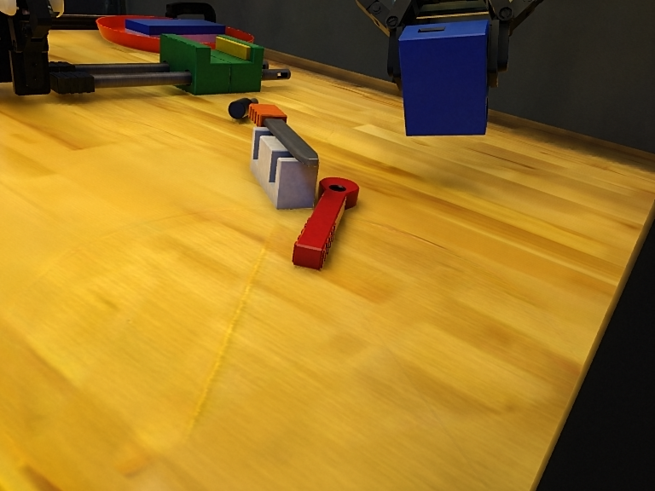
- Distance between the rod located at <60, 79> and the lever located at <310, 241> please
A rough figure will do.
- 36 cm
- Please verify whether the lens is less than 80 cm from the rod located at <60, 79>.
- Yes
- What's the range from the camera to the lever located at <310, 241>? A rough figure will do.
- 33 cm
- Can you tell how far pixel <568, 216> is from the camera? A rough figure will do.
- 46 cm
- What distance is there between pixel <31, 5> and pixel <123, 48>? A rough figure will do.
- 39 cm
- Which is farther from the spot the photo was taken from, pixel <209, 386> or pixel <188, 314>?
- Pixel <188, 314>
